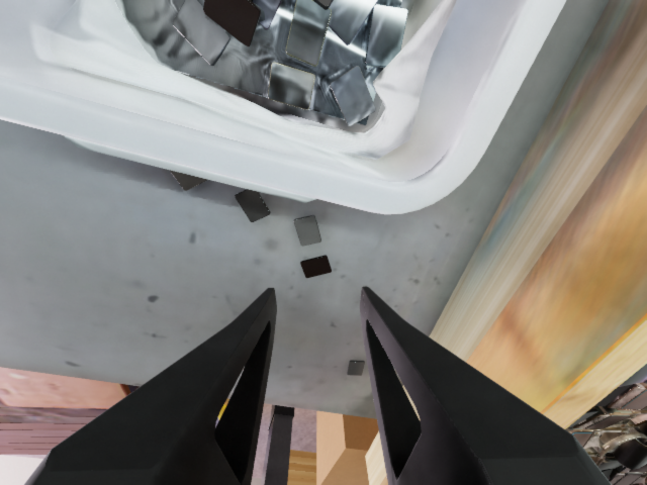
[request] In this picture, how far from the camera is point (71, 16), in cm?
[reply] 8.5 cm.
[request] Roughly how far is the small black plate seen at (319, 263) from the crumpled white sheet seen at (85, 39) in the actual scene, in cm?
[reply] 14.1 cm.
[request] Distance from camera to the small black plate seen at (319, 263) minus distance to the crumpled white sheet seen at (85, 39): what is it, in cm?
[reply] 6.8 cm.
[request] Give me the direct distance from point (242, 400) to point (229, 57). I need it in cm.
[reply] 13.5 cm.
